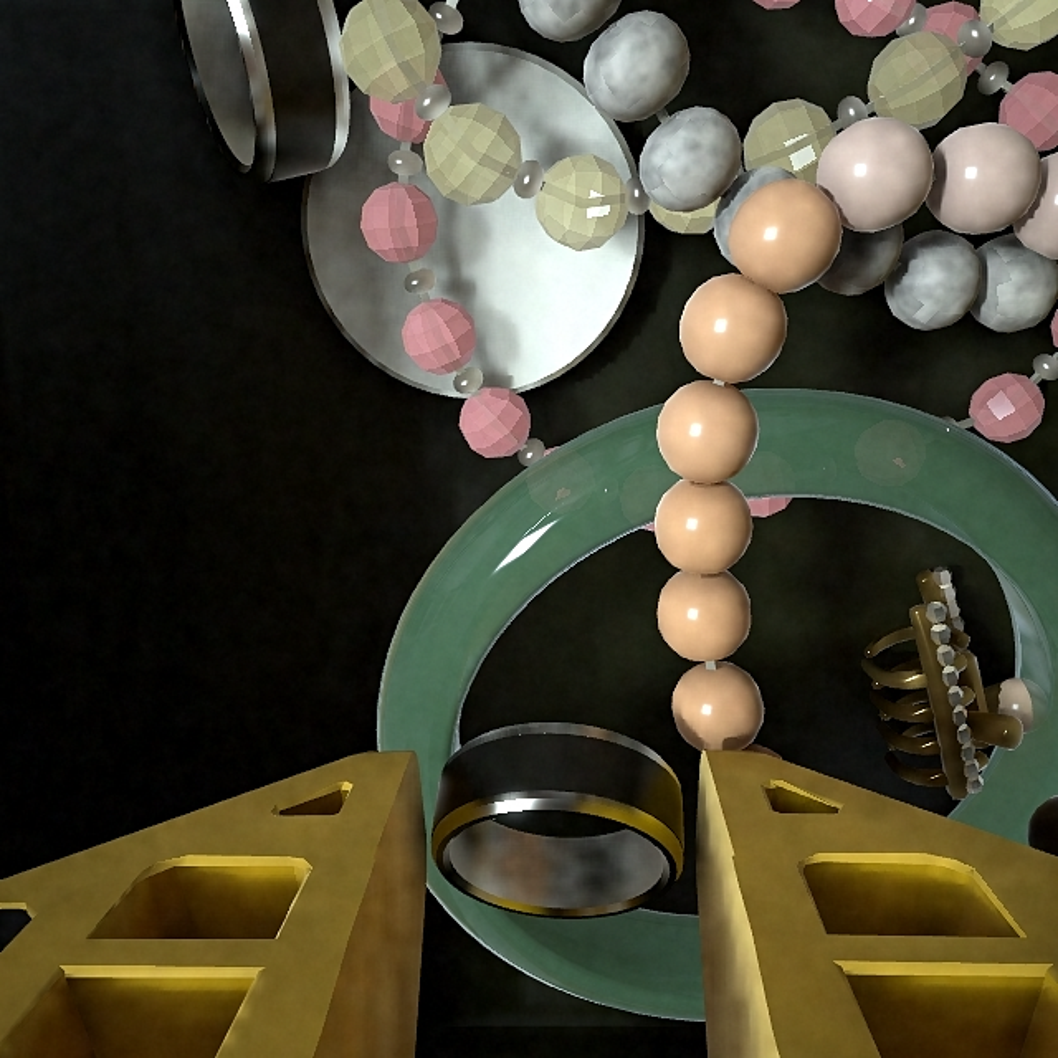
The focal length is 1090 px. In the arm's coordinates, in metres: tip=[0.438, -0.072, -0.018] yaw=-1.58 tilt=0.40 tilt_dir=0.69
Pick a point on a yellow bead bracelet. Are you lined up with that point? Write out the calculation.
Yellow bead bracelet: at (462, 139)
Where the gripper would land: (630, 667)
Error right in the picture ~ -0.007 m
Error up in the picture ~ 0.053 m
Picture right, in the arm's axes = (cos(yaw), sin(yaw)) = (cos(-1.58), sin(-1.58)) = (-0.009, -1.000)
Picture up, in the arm's axes = (-sin(yaw), cos(yaw)) = (1.000, -0.009)
Move = error right * picture right + error up * picture up = -0.007 * (-0.009, -1.000) + 0.053 * (1.000, -0.009) = (0.053, 0.007) m
New position = tip + move = (0.438, -0.072) + (0.053, 0.007) = (0.491, -0.065) m
Distance to move = sqrt(0.053**2 + 0.007**2) = 0.053 m
Lined up (within 0.02 m)? 0.053 >= 0.02, so no
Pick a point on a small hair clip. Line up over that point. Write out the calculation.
Small hair clip: at (953, 710)
Where the gripper would land: (630, 667)
Error right in the picture ~ 0.033 m
Error up in the picture ~ 0.000 m
Picture right, in the arm's axes = (cos(yaw), sin(yaw)) = (cos(-1.58), sin(-1.58)) = (-0.009, -1.000)
Picture up, in the arm's axes = (-sin(yaw), cos(yaw)) = (1.000, -0.009)
Move = error right * picture right + error up * picture up = 0.033 * (-0.009, -1.000) + 0.000 * (1.000, -0.009) = (0.000, -0.033) m
New position = tip + move = (0.438, -0.072) + (0.000, -0.033) = (0.438, -0.105) m
Distance to move = sqrt(0.000**2 + (-0.033)**2) = 0.033 m
Lined up already (within 0.02 m)? 0.033 >= 0.02, so no
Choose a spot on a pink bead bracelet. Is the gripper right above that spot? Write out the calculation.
Pink bead bracelet: at (501, 424)
Where the gripper would land: (630, 667)
Error right in the picture ~ -0.009 m
Error up in the picture ~ 0.030 m
Picture right, in the arm's axes = (cos(yaw), sin(yaw)) = (cos(-1.58), sin(-1.58)) = (-0.009, -1.000)
Picture up, in the arm's axes = (-sin(yaw), cos(yaw)) = (1.000, -0.009)
Move = error right * picture right + error up * picture up = -0.009 * (-0.009, -1.000) + 0.030 * (1.000, -0.009) = (0.030, 0.009) m
New position = tip + move = (0.438, -0.072) + (0.030, 0.009) = (0.468, -0.063) m
Distance to move = sqrt(0.030**2 + 0.009**2) = 0.031 m
Lined up (within 0.02 m)? 0.031 >= 0.02, so no
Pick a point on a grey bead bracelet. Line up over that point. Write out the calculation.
Grey bead bracelet: at (627, 90)
Where the gripper would land: (630, 667)
Error right in the picture ~ 0.004 m
Error up in the picture ~ 0.056 m
Picture right, in the arm's axes = (cos(yaw), sin(yaw)) = (cos(-1.58), sin(-1.58)) = (-0.009, -1.000)
Picture up, in the arm's axes = (-sin(yaw), cos(yaw)) = (1.000, -0.009)
Move = error right * picture right + error up * picture up = 0.004 * (-0.009, -1.000) + 0.056 * (1.000, -0.009) = (0.056, -0.005) m
New position = tip + move = (0.438, -0.072) + (0.056, -0.005) = (0.494, -0.077) m
Distance to move = sqrt(0.056**2 + (-0.005)**2) = 0.056 m
Lined up already (within 0.02 m)? 0.056 >= 0.02, so no
